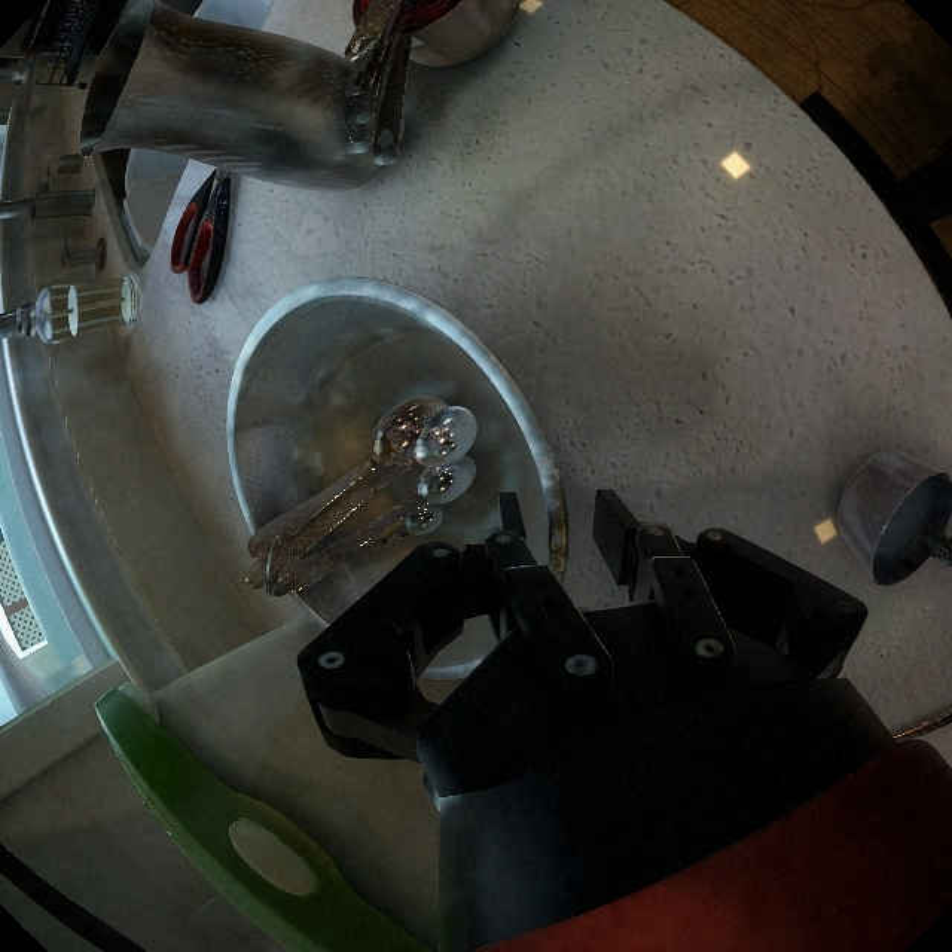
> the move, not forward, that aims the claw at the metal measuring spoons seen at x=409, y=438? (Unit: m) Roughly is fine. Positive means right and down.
(-0.06, -0.01)
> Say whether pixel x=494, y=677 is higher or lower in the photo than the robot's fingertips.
lower
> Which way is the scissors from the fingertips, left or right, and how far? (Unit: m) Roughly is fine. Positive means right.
-0.24
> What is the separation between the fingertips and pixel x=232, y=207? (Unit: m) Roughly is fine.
0.34
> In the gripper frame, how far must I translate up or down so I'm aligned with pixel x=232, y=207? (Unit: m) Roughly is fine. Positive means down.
-0.18
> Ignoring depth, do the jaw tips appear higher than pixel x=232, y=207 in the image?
no
